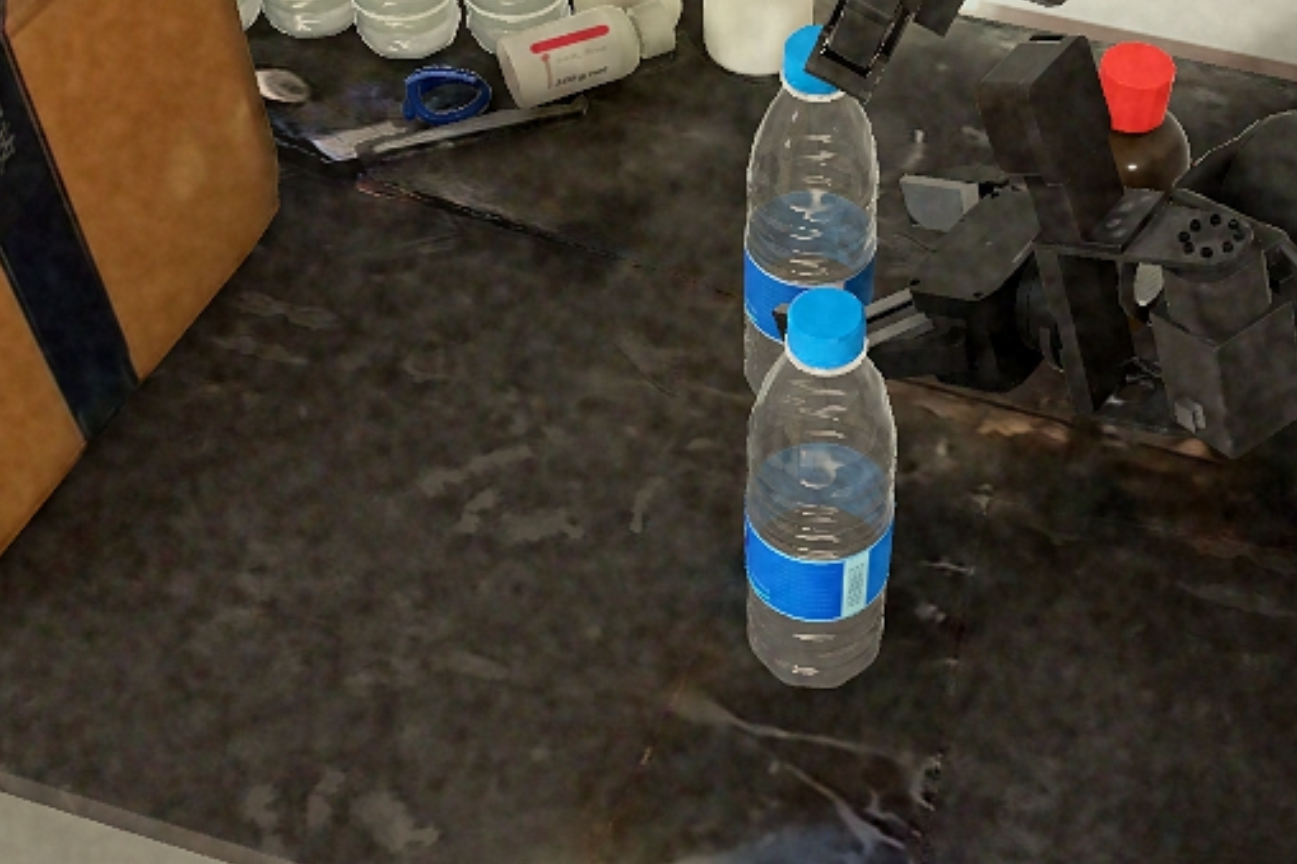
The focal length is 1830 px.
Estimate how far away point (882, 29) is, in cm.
61.6
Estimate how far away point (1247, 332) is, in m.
0.74
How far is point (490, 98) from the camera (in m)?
1.09
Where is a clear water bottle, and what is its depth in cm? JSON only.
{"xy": [793, 541], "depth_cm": 75.4}
